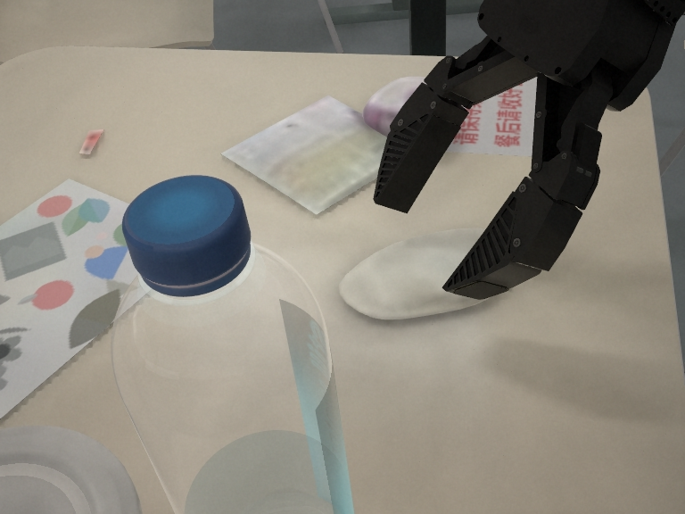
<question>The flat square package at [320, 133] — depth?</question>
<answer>About 57.3 centimetres.</answer>
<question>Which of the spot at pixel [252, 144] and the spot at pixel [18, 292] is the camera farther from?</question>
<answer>The spot at pixel [252, 144].</answer>
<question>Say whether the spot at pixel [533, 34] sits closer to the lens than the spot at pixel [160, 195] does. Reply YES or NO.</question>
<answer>NO.</answer>
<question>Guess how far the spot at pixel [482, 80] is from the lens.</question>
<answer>About 42.0 centimetres.</answer>
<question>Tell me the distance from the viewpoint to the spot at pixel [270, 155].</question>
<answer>About 56.0 centimetres.</answer>
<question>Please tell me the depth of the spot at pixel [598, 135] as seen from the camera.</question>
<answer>About 36.7 centimetres.</answer>
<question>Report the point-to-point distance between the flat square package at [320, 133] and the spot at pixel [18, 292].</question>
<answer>About 24.3 centimetres.</answer>
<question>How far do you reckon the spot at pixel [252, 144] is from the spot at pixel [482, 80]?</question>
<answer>About 21.7 centimetres.</answer>
